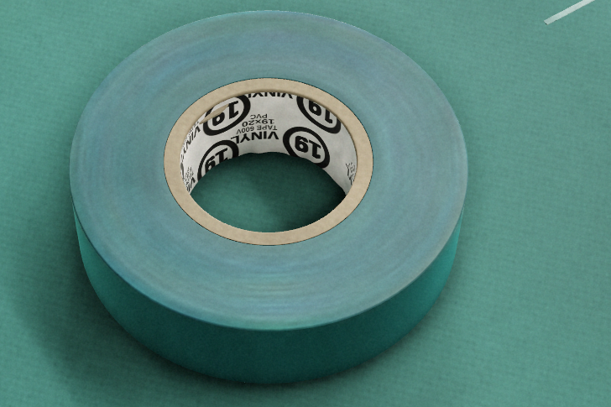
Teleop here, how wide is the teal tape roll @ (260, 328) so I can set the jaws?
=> Close to 0.070 meters.
